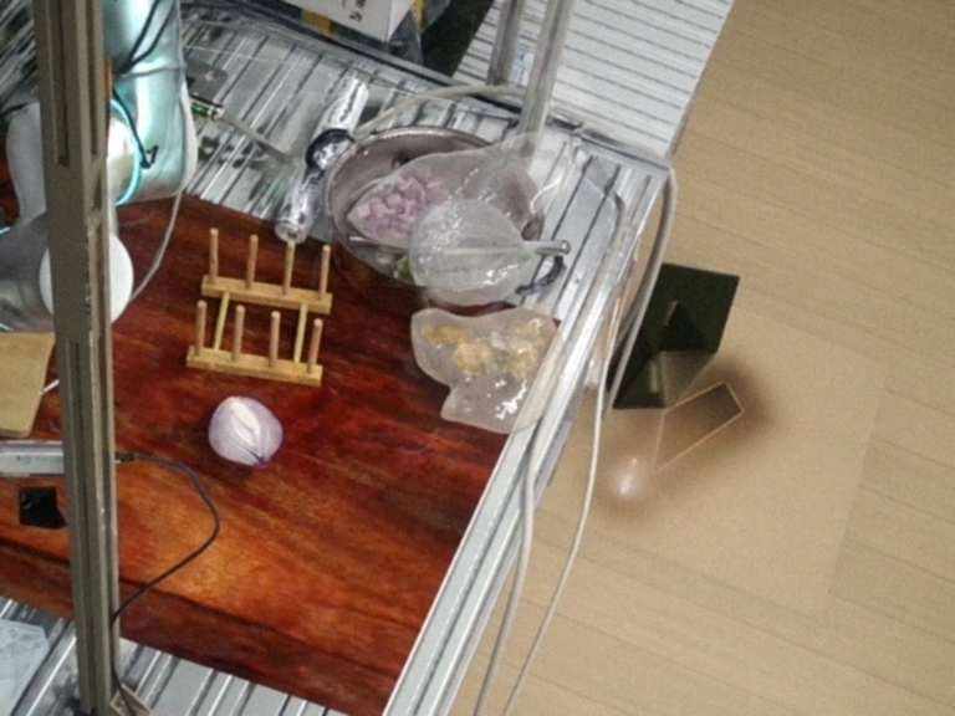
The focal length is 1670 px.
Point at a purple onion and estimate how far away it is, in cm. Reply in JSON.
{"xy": [240, 445], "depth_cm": 184.3}
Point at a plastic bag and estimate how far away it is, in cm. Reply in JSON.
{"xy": [507, 347], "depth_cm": 195.0}
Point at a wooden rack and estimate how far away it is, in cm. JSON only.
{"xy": [297, 374], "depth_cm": 194.4}
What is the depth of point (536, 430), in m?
1.986
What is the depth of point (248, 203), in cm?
212.0
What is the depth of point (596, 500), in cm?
283.9
